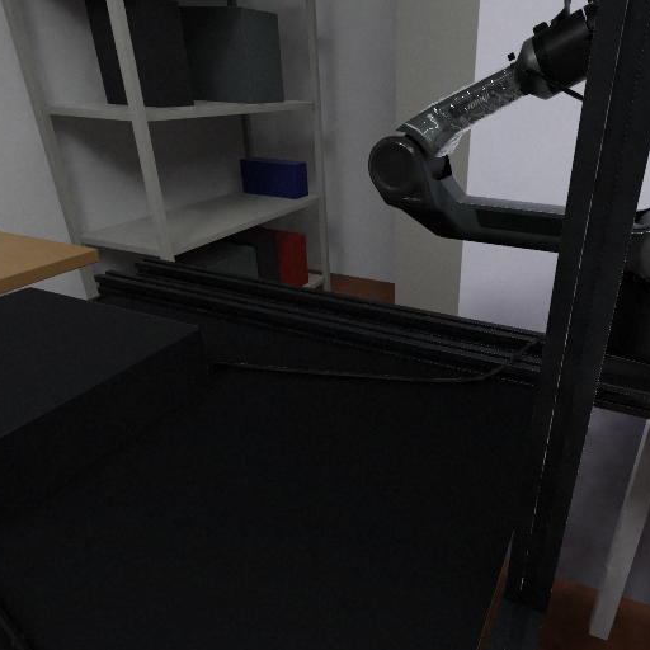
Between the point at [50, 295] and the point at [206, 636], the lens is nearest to the point at [206, 636].
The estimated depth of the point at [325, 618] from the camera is 0.33 m.
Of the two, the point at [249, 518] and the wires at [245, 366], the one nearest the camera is the point at [249, 518].
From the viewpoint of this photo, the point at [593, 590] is 1.11 m away.
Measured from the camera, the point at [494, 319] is 0.93 m away.
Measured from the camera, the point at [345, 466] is 0.47 m away.
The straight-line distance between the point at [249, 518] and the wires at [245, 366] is 0.24 m.
